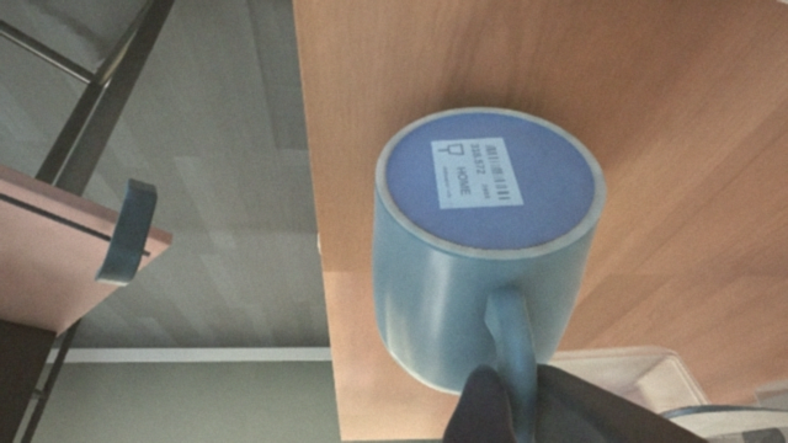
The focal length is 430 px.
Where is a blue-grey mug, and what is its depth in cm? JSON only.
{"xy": [528, 220], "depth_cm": 13.0}
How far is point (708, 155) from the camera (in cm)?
21.0
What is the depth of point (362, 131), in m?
0.189
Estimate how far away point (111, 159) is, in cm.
146.6
